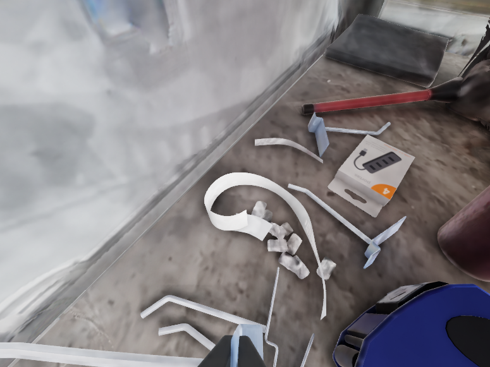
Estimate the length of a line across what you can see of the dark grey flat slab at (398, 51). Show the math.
True size: about 18.7 cm
Endpoints: (342, 34), (440, 64)
Size in pixels = sqrt((440 - 342)^2 + (64 - 34)^2) = 102 px
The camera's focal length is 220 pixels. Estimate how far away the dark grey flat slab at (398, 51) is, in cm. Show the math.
Distance from the camera = focal length * true size / size in pixels = 220 * 18.7 / 102 = 40.3 cm
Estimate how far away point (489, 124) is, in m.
0.315
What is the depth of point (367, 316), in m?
0.158
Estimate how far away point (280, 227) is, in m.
0.218
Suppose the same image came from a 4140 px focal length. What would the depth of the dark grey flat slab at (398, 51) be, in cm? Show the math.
Distance from the camera = focal length * true size / size in pixels = 4140 * 18.7 / 102 = 759.0 cm
